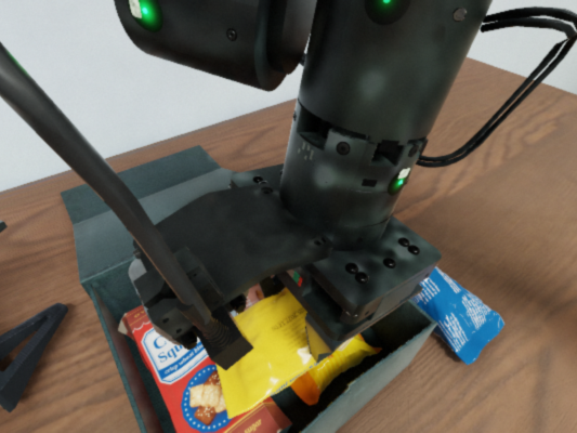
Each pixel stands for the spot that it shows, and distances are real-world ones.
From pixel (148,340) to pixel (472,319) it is 276 mm.
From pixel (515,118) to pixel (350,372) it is 586 mm.
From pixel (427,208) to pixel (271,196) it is 337 mm.
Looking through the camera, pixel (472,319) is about 305 mm away.
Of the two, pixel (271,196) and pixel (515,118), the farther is pixel (515,118).
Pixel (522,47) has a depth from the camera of 1192 mm.
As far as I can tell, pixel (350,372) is 288 mm from the camera.
